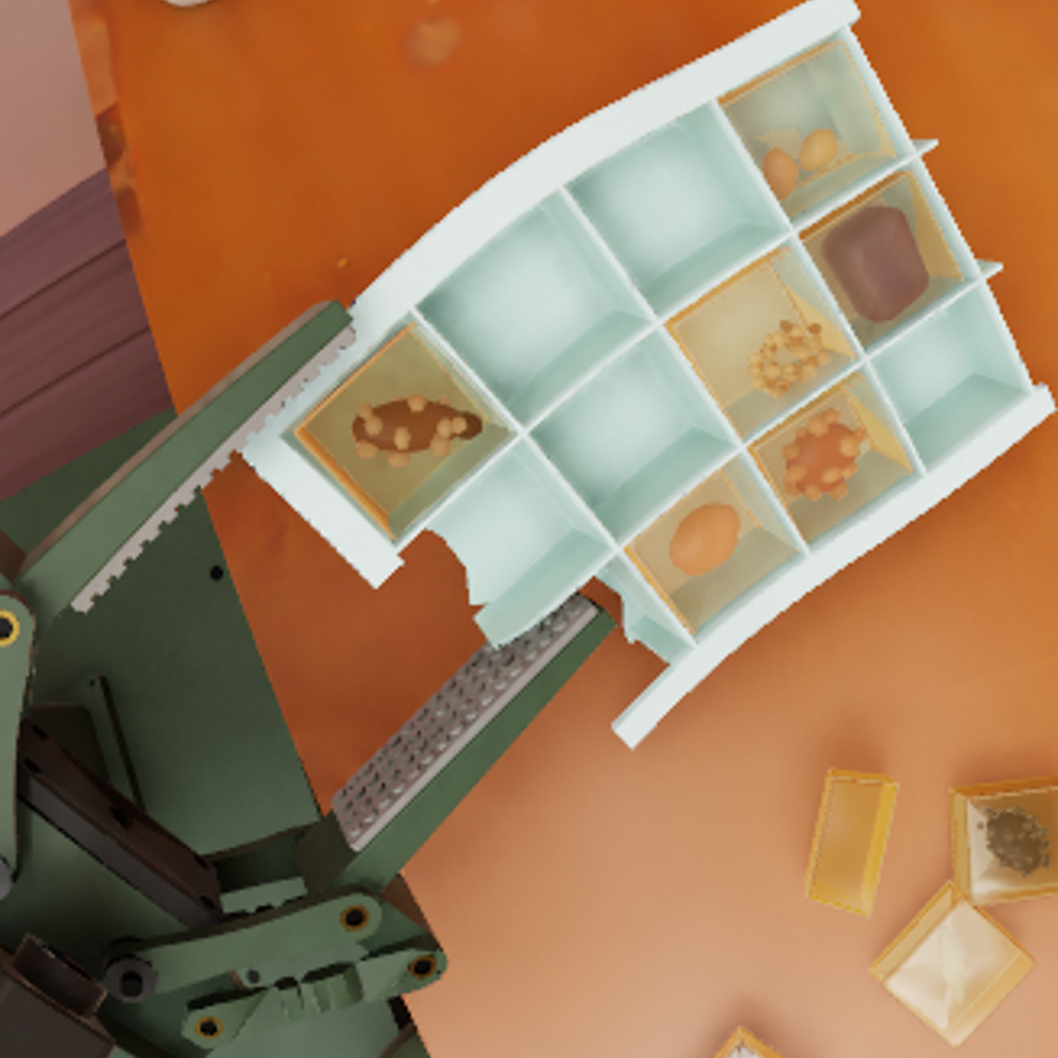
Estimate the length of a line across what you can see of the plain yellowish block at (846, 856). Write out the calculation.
Actual span: about 3.2 cm
Endpoints: (835, 908), (864, 773)
Span in the image = sqrt((864 - 835)^2 + (908 - 773)^2) = 138 px
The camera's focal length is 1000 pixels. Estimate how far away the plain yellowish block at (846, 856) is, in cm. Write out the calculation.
Distance from the camera = focal length * actual span / span in the image = 1000 * 3.2 / 138 = 23.2 cm
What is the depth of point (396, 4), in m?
0.274
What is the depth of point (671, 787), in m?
0.253
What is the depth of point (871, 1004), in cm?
24.4
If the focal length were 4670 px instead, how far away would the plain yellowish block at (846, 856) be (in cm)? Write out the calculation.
Distance from the camera = focal length * actual span / span in the image = 4670 * 3.2 / 138 = 108.3 cm
